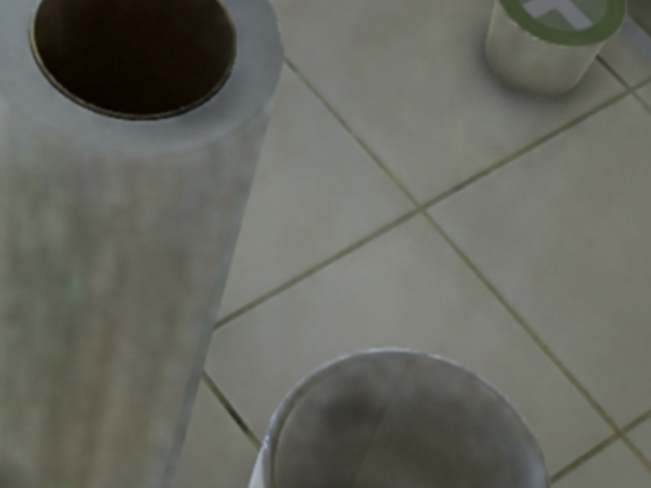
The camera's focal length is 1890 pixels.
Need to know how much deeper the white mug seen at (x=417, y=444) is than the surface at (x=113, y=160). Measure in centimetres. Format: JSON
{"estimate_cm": 23.9}
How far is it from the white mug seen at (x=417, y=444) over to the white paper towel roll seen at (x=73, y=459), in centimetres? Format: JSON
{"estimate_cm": 16.4}
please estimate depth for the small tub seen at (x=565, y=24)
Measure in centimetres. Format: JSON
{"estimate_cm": 71.9}
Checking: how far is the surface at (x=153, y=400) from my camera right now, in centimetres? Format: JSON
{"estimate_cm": 44.2}
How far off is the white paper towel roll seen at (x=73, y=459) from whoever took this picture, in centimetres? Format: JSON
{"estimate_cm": 45.7}
